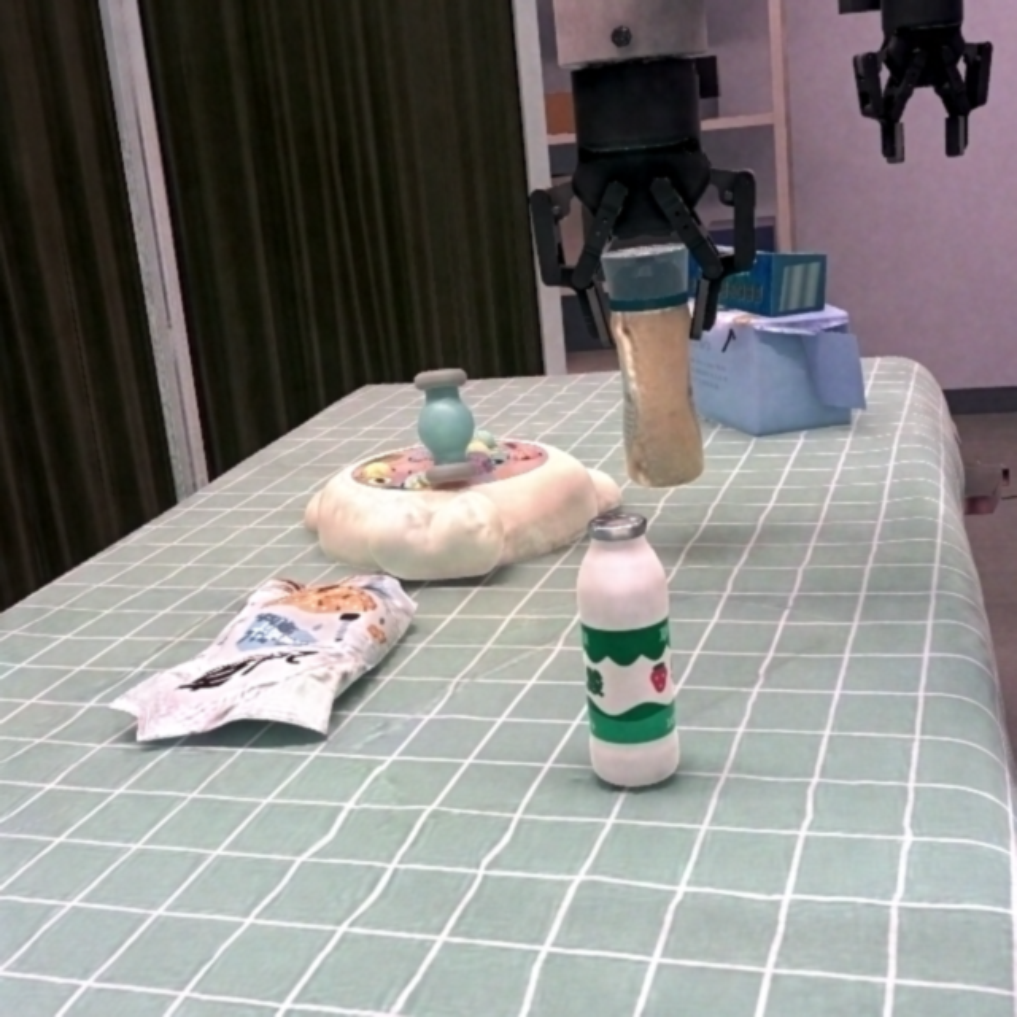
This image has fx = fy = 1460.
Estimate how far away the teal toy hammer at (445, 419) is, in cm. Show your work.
Real size ~ 7.2 cm
Endpoints: (440, 370), (452, 481)
Size in pixels = sqrt((452 - 440)**2 + (481 - 370)**2) = 112 px
Distance from the camera = focal length * real size / size in pixels = 1460 * 7.2 / 112 = 93.9 cm
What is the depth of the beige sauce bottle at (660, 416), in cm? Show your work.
Real size ~ 10.9 cm
Endpoints: (649, 311), (668, 489)
Size in pixels = sqrt((668 - 649)**2 + (489 - 311)**2) = 179 px
Distance from the camera = focal length * real size / size in pixels = 1460 * 10.9 / 179 = 88.9 cm
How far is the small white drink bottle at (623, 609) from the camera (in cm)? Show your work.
Real size ~ 11.5 cm
Endpoints: (617, 511), (635, 786)
Size in pixels = sqrt((635 - 617)**2 + (786 - 511)**2) = 276 px
Distance from the camera = focal length * real size / size in pixels = 1460 * 11.5 / 276 = 60.8 cm
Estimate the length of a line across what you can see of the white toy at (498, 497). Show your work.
Real size ~ 21.2 cm
Endpoints: (319, 539), (606, 473)
Size in pixels = sqrt((606 - 319)**2 + (539 - 473)**2) = 294 px
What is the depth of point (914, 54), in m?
1.368
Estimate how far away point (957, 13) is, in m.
1.352
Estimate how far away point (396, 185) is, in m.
1.716
